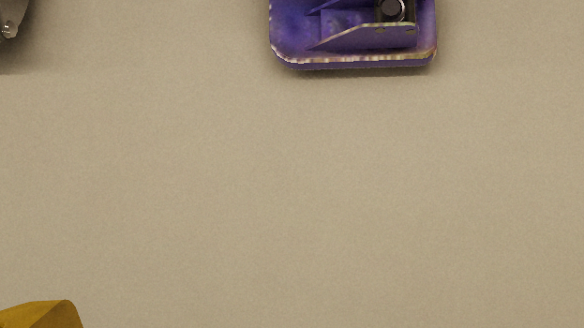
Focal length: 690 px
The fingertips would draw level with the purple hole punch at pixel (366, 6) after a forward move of 12.4 cm.
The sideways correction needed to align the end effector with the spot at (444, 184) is 2.5 cm right.
